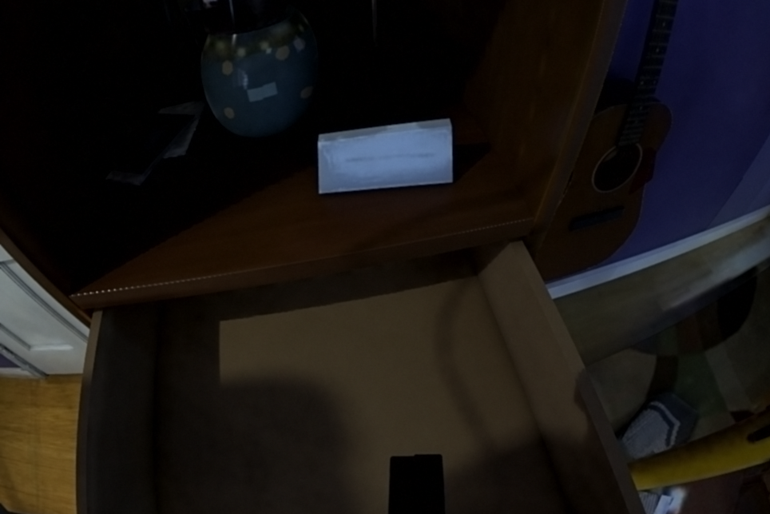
is pixel (110,130) on the gripper's right side
A) No
B) Yes
A) No
How far is the fingertip position from pixel (490,146)?
A) 0.255 metres
B) 0.127 metres
C) 0.063 metres
D) 0.512 metres
A) 0.255 metres
Up or down relative to the camera picture to get the arm pointing at pixel (110,130)?
A) down
B) up
B) up
Should you shift left or right to be lined up with pixel (517,406)?
A) left
B) right
B) right
How far forward, along the gripper's axis, is pixel (517,406) from the tips of the jaws?
A) 0.171 metres
B) 0.369 metres
C) 0.080 metres
A) 0.171 metres
how far is pixel (110,130) in front of gripper along the direction its pointing
A) 0.220 metres
B) 0.409 metres
A) 0.220 metres
